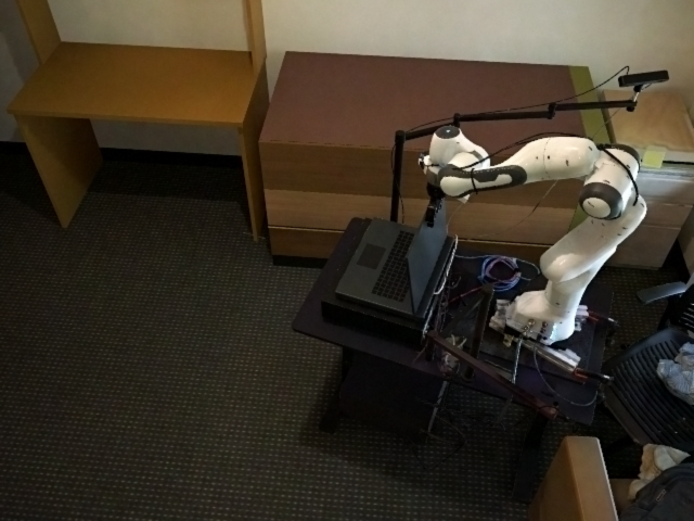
Say the depth of the black computer near (x=403, y=265).
[1] 2.29 meters
[2] 4.43 meters
[3] 8.57 meters
[4] 1.18 meters
1

Looking at this photo, what's the depth of pixel (x=550, y=322)?
[1] 4.26 meters
[2] 8.62 meters
[3] 2.10 meters
3

How far is pixel (x=87, y=394) from pixel (x=550, y=322)?
[1] 2.80 meters
[2] 1.97 meters
2

Depth to pixel (x=183, y=35), please.
[1] 0.84 meters
[2] 6.71 meters
[3] 1.68 meters
[4] 3.36 meters
4

Distance of pixel (x=64, y=358) from the lens?
[1] 1.73 meters
[2] 5.22 meters
[3] 0.99 meters
[4] 3.00 meters
4

